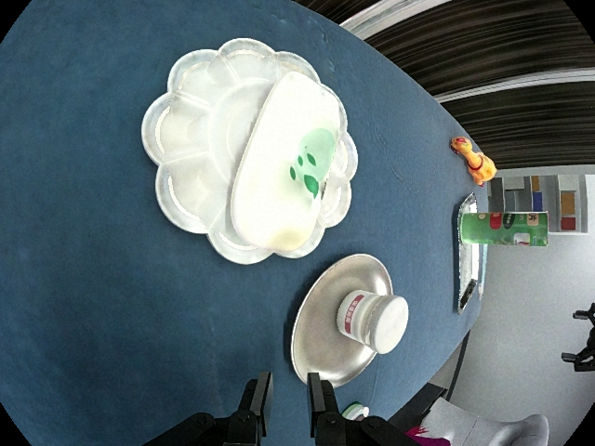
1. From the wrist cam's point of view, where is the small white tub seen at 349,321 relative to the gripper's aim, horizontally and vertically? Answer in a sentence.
The move is 50 mm right and 11 mm up.
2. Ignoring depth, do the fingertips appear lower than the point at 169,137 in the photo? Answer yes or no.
Yes.
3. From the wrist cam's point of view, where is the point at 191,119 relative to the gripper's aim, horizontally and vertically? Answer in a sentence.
The move is 63 mm left and 165 mm up.
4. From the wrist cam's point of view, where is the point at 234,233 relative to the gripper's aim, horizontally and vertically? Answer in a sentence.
The move is 37 mm left and 92 mm up.
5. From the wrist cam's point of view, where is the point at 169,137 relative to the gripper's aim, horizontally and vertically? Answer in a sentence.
The move is 74 mm left and 152 mm up.
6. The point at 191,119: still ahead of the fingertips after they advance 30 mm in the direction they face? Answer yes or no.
No.
